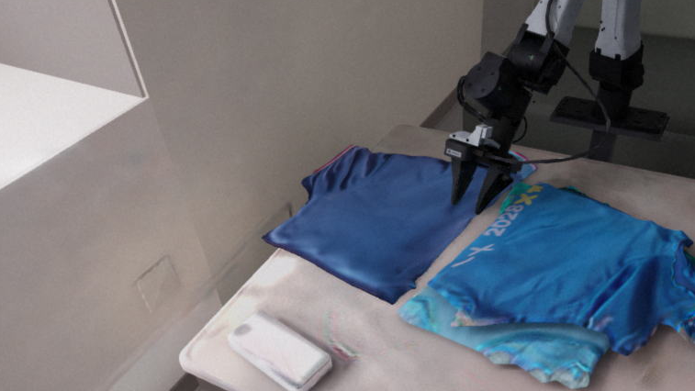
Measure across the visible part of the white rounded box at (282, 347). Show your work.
True size: about 6.9 cm
Endpoints: (264, 372), (294, 331)
Size in the image = sqrt((294 - 264)^2 + (372 - 331)^2) = 51 px
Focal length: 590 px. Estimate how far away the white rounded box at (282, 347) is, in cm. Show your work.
Distance = focal length * true size / size in the image = 590 * 6.9 / 51 = 79.8 cm
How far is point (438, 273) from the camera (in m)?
0.87
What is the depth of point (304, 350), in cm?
79.0
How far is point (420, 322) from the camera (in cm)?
82.3
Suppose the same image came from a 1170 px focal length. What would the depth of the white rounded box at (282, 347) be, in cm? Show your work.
Distance = focal length * true size / size in the image = 1170 * 6.9 / 51 = 158.3 cm
